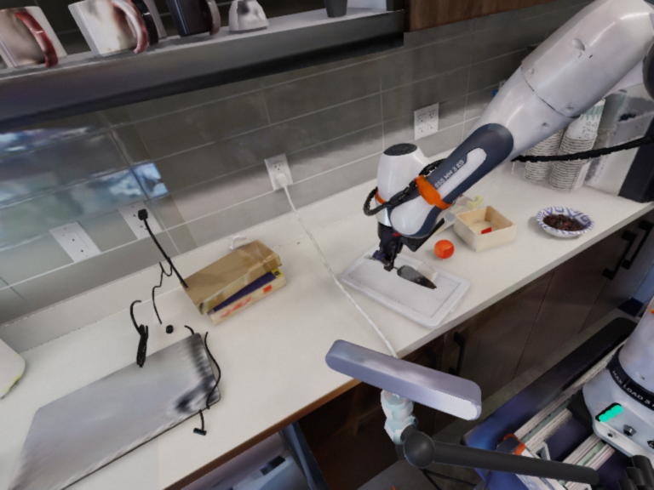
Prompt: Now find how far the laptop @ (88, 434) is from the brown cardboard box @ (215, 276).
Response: 45.6 cm

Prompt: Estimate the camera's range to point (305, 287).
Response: 99.0 cm

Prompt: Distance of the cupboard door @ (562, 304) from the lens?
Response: 119.4 cm

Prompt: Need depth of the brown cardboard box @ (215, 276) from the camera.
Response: 95.7 cm

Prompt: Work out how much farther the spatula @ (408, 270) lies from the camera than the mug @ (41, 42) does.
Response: 39.2 cm

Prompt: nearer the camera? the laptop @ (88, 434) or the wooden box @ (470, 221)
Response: the laptop

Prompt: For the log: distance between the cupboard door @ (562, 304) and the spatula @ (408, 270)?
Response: 77.0 cm

